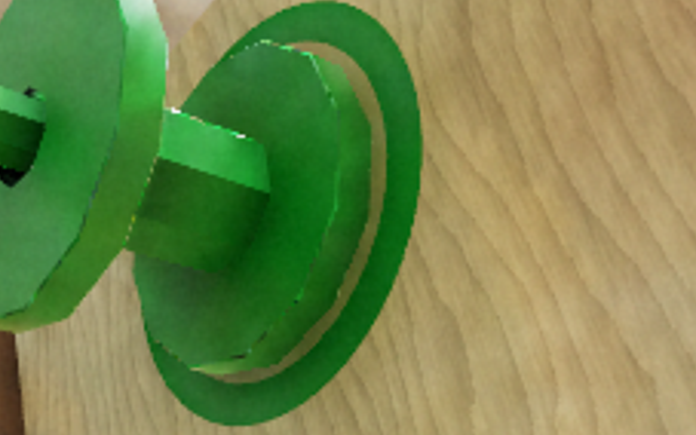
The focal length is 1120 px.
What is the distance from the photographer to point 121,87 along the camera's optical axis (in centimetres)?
12.0

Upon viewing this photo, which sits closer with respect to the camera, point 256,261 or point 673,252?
point 673,252

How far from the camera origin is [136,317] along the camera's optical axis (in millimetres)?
177

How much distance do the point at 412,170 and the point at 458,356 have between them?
0.03m

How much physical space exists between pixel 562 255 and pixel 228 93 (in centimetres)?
6.2

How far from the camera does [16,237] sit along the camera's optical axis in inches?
5.10

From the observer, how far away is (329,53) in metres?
0.16

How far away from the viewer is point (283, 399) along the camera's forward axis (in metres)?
0.15

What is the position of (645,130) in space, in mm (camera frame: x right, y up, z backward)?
(29, 9, -116)

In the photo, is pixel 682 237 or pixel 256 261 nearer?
pixel 682 237

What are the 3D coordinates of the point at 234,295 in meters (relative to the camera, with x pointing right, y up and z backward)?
(-0.015, -0.010, -0.149)

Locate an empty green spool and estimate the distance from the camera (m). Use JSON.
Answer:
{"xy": [259, 176], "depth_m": 0.149}

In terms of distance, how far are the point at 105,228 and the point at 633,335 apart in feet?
0.18

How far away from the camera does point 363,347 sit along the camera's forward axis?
0.14 meters

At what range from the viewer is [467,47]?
0.451ft

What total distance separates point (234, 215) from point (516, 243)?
40 millimetres

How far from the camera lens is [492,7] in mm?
136
